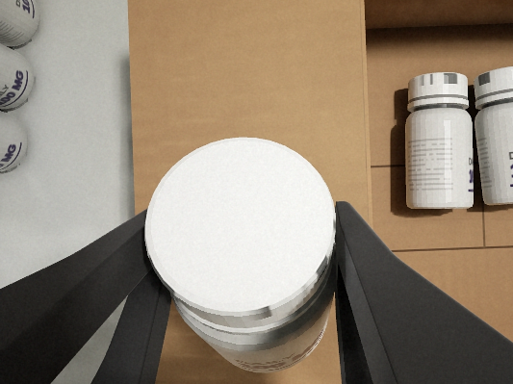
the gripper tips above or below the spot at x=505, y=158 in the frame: below
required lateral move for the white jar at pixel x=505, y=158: right
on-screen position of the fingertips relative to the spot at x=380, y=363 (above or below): above
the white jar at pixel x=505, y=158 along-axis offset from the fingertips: 149 millimetres
